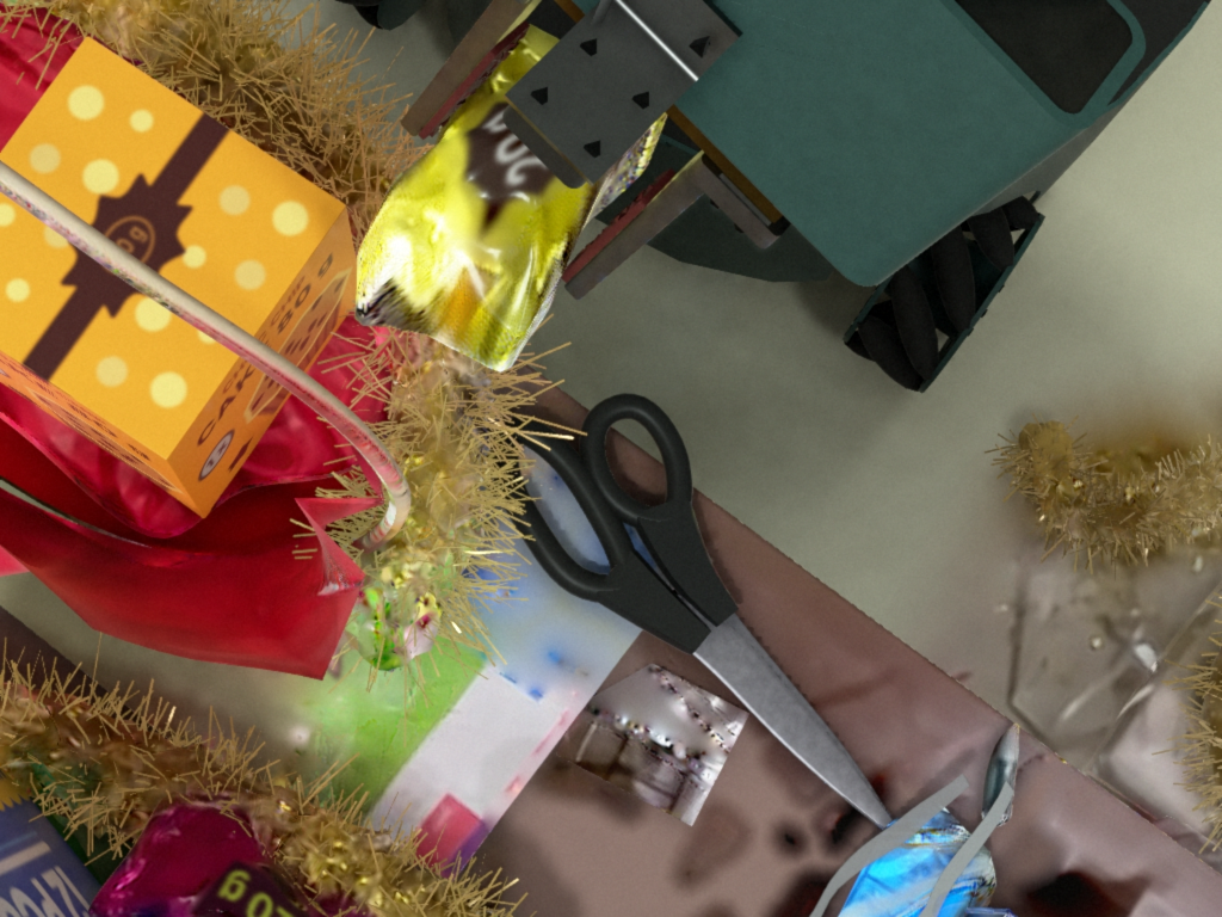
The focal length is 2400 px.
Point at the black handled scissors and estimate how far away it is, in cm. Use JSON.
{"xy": [704, 621], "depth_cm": 79.3}
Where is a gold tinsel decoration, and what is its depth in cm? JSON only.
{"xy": [104, 749], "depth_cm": 71.9}
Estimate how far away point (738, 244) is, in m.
1.445
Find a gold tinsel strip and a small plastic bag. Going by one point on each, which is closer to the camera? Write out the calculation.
Gold tinsel strip: pixel (399, 603), depth ≈ 71.9 cm
Small plastic bag: pixel (668, 714), depth ≈ 79.4 cm
Comparison: 71.9 < 79.4
Closer: gold tinsel strip
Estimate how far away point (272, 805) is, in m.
0.721
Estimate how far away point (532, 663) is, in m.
0.792
